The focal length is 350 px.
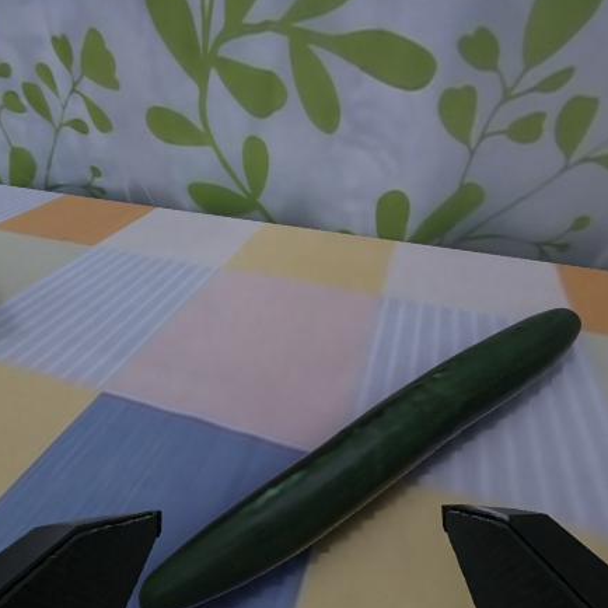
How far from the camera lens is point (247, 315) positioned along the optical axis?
0.873 ft

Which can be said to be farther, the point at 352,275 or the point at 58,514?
the point at 352,275

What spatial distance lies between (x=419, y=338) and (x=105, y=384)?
0.21 m

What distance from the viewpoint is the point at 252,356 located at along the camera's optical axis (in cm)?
23.3

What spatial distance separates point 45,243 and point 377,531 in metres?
0.40

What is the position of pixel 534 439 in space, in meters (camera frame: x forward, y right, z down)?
(0.178, 0.122, 0.072)

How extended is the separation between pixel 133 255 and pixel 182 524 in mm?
260

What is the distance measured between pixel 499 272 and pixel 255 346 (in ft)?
0.73

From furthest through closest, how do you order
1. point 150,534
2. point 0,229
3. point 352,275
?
point 0,229 → point 352,275 → point 150,534

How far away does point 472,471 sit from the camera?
0.17m

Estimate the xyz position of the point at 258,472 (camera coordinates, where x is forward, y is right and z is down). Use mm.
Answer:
(172, -22, 83)

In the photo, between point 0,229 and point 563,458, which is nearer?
point 563,458

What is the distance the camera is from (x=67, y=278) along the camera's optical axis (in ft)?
1.03

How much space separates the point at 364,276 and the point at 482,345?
0.427 ft

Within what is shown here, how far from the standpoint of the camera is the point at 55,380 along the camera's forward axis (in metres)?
0.22

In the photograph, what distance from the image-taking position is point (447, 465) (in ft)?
0.56

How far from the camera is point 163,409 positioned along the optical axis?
20.4cm

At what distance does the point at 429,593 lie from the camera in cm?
13.2

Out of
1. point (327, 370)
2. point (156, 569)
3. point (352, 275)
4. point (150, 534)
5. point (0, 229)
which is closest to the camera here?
point (150, 534)

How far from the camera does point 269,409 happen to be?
200 mm

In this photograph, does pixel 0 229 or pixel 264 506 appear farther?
pixel 0 229

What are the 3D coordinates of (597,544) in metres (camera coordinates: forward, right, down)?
(0.141, 0.124, 0.102)

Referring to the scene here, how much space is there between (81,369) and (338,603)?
0.20 metres
